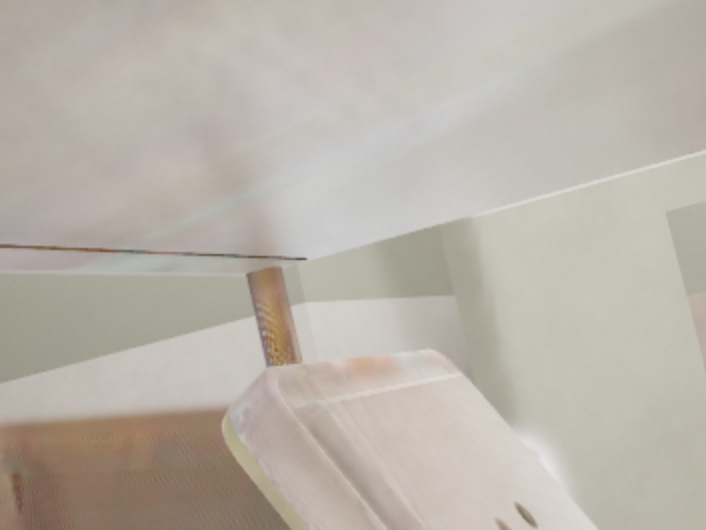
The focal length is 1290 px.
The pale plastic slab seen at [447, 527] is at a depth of 601mm.
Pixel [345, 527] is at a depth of 554mm.
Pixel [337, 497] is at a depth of 555mm.
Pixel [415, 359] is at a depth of 828mm.
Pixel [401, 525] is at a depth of 572mm.
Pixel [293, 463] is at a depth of 562mm.
